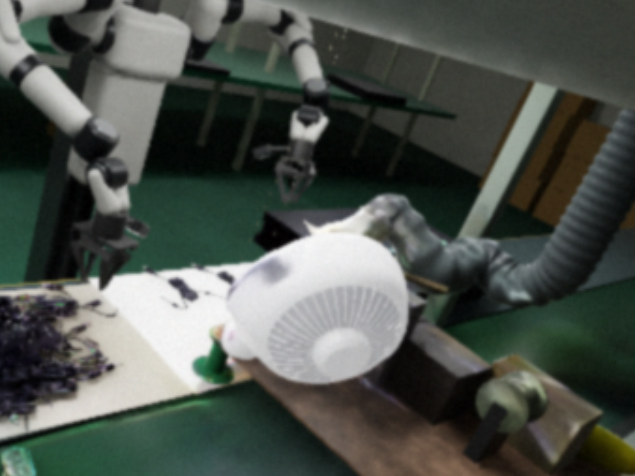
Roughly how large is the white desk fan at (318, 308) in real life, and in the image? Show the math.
Actual size ≈ 26.7 cm
Endpoints: (227, 308), (407, 308)
Apparent size = 407 − 227 = 180 px
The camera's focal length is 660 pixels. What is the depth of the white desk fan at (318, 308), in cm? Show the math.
Distance = focal length × actual size ÷ apparent size = 660 × 26.7 ÷ 180 = 97.9 cm
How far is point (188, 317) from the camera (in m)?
1.303
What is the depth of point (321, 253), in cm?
94.6
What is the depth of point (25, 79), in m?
1.093
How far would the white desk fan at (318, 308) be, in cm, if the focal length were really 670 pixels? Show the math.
Distance = focal length × actual size ÷ apparent size = 670 × 26.7 ÷ 180 = 99.4 cm
